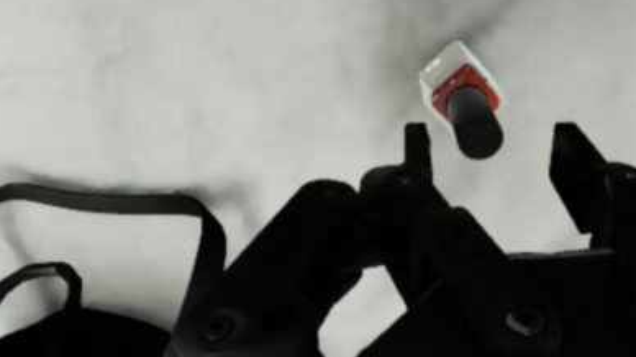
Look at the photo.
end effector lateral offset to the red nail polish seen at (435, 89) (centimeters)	1.5 to the left
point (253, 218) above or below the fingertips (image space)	below
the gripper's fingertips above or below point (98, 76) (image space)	below
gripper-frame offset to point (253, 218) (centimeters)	11.2 to the left, 8.8 down, 8.7 forward
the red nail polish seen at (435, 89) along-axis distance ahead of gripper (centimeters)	4.6
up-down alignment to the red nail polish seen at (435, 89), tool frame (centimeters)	0.5 up
